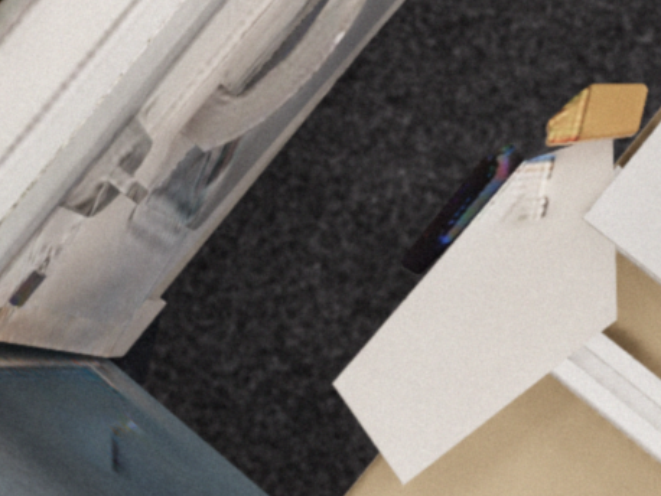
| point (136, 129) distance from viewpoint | 624 mm |
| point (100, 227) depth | 729 mm |
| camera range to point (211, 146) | 723 mm |
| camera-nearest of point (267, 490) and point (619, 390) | point (619, 390) |
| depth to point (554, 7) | 1093 mm |
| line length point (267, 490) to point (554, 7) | 351 mm |
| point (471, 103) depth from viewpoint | 1092 mm |
